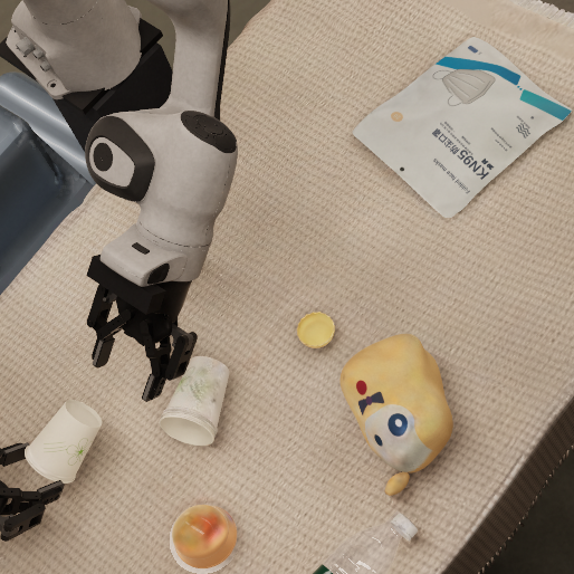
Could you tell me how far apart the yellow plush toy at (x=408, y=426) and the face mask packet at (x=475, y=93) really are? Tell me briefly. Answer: Close to 0.51 meters.
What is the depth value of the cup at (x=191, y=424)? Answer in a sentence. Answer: It's roughly 1.69 meters from the lens.
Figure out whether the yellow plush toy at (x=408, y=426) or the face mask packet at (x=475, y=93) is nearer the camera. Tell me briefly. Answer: The yellow plush toy, it seems.
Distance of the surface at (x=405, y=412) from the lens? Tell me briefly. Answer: Depth: 1.54 meters.
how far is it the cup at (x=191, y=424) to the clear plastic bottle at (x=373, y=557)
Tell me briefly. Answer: ~0.31 meters
